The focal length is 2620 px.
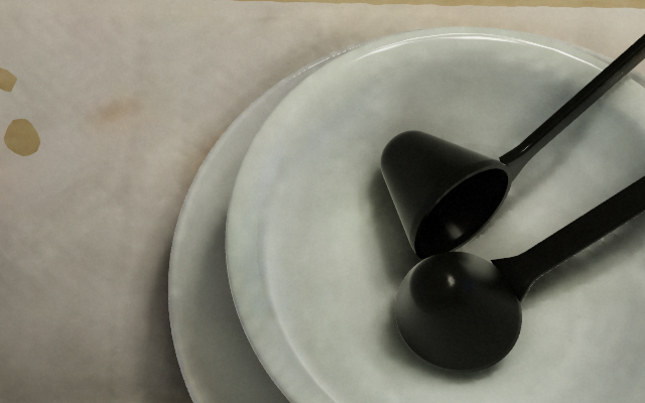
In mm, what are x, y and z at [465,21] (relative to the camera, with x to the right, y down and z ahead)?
(42, -53, 768)

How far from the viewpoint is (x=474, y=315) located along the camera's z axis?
2.217ft

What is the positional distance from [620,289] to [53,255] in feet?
0.51

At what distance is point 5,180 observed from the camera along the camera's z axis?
734 millimetres

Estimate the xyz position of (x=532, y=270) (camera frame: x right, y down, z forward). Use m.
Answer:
(0.056, 0.018, 0.694)

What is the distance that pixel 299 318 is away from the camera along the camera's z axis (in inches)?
27.03

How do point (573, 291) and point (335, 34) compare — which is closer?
point (573, 291)

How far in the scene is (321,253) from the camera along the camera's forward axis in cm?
70.3

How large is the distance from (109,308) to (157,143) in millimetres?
53

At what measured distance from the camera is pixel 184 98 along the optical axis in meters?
0.75

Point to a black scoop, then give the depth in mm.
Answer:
(435, 214), 711 mm

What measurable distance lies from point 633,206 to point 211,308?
0.12 metres

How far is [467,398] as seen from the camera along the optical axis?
2.261 feet

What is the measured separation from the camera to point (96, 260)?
0.72 metres

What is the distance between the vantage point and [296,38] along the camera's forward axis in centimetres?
76.1

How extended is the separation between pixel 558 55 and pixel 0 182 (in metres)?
0.16
